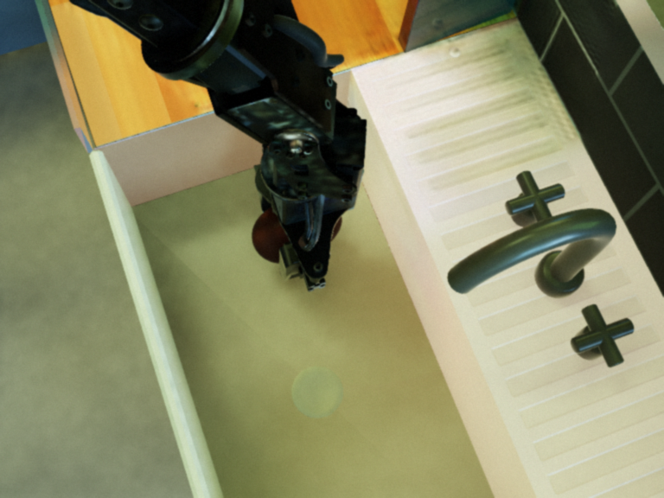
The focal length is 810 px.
1. Which one is more distant from the lens: the point at column 299, row 98 or the point at column 650, row 237? Answer in a sentence.
Measured from the camera, the farther of the point at column 299, row 98 and the point at column 650, row 237 is the point at column 650, row 237.
2. Looking at this photo, is the point at column 660, row 174 farther from the camera than the point at column 275, row 76? Return a boolean.
True
3. How far into the scene is the point at column 172, row 63, counting from the camera? Report lengths in mm. Answer in a sentence.
The depth at the point at column 172, row 63 is 314 mm.
4. Can you estimate how far the point at column 275, row 76 is from the point at column 660, row 174? Report lengths in mm. Answer in a sentence.
distance from the point at column 660, row 174 to the point at column 275, row 76 is roughly 219 mm
